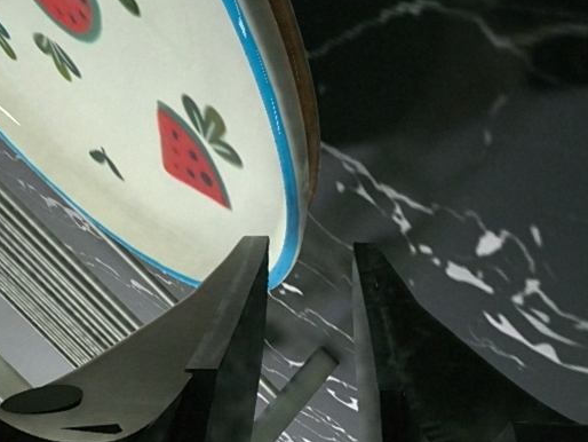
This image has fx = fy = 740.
Robot self-check: advance 7 inches in gripper direction; still short of the silver metal dish rack @ (63, 299)? True or false? False
How should I move, left or right, to get my gripper in line with the silver metal dish rack @ (63, 299)? Use a full sentence. In the photo, the silver metal dish rack @ (63, 299) is found to the left of the gripper.
Give the lateral move that would center the gripper on the point at (556, 222). Use a full sentence. Measured sideways from the fingers, the position of the point at (556, 222) is 2.0 inches right.
